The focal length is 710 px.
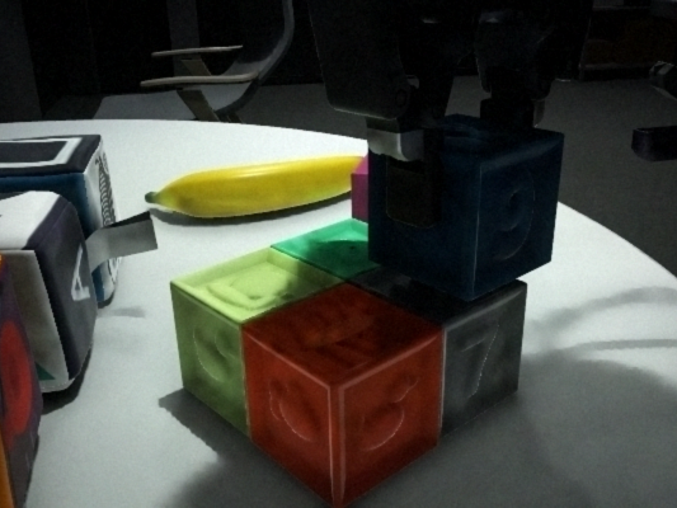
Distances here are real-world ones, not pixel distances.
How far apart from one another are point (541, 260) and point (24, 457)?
0.207m

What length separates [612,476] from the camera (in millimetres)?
263

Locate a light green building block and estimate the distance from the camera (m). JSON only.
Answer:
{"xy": [210, 338], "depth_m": 0.296}

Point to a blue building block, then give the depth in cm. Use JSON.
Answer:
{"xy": [490, 226], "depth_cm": 25.8}

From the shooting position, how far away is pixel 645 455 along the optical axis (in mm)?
273

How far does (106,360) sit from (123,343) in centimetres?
1.6

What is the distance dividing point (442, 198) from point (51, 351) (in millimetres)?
176

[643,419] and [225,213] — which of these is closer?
[643,419]

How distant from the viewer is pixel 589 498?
9.95 inches

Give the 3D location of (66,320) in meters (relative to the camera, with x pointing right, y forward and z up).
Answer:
(-0.116, 0.305, -0.029)

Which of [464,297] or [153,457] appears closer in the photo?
[464,297]

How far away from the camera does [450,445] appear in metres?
0.282

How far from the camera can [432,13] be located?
23.8 cm

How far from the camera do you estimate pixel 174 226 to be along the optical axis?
0.513 m

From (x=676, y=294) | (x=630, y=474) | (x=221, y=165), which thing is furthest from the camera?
(x=221, y=165)

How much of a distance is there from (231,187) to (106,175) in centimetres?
10.4

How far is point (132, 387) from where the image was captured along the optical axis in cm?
32.4

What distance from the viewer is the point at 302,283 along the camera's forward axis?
0.998 feet

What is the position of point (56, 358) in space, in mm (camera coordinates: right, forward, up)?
(-120, 303, -45)

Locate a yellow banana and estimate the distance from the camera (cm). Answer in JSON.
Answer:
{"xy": [248, 198], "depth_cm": 51.0}

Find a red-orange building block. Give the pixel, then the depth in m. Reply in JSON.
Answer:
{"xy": [333, 386], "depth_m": 0.228}
